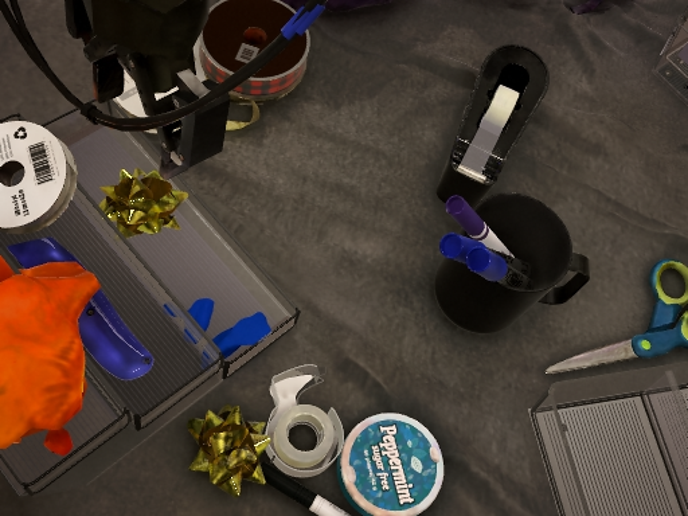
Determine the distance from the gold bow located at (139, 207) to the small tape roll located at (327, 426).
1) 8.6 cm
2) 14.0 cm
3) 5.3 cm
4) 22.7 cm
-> 4
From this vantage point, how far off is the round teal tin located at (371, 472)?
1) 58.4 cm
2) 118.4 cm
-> 1
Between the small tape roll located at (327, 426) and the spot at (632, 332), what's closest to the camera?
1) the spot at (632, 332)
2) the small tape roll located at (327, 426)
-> 2
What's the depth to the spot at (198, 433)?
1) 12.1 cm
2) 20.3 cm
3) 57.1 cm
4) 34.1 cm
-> 3
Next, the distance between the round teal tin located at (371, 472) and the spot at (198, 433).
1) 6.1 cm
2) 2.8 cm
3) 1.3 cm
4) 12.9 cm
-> 4
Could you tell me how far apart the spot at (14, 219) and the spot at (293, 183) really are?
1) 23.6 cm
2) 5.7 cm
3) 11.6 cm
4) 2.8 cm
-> 1
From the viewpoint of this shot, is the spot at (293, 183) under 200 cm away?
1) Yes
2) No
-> 1
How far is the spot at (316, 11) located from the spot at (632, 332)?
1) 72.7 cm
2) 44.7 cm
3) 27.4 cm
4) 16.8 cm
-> 2
